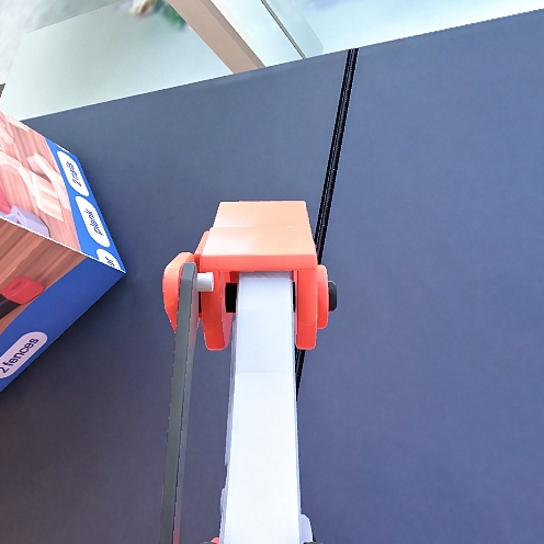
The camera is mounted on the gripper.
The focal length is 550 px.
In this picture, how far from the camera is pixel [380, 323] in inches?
9.7 inches
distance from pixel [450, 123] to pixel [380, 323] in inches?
4.0 inches
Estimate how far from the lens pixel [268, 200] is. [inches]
12.0 inches
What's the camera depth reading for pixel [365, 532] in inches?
8.7 inches
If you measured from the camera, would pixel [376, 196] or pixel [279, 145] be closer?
Pixel [376, 196]
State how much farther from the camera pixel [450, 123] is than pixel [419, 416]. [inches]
1.4 inches
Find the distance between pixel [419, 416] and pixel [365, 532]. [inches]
2.0 inches
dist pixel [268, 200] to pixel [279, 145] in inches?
1.3 inches
